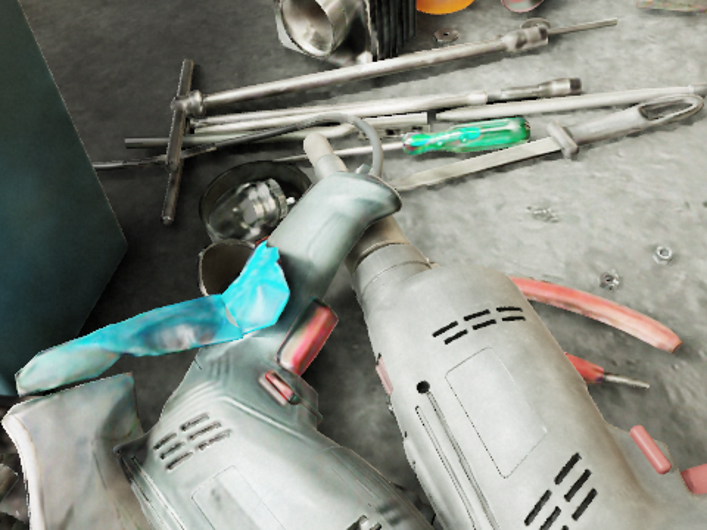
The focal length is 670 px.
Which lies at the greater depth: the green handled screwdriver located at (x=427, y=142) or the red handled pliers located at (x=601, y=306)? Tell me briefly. The green handled screwdriver, I'd say.
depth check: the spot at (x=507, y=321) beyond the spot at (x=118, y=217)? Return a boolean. false
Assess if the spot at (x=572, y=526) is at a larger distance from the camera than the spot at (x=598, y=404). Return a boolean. false
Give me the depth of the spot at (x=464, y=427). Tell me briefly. Estimated at 11.1 inches.
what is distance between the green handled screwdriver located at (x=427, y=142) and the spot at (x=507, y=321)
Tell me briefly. 7.6 inches
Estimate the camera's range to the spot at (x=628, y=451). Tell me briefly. 10.8 inches from the camera.
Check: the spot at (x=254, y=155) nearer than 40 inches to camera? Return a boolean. true
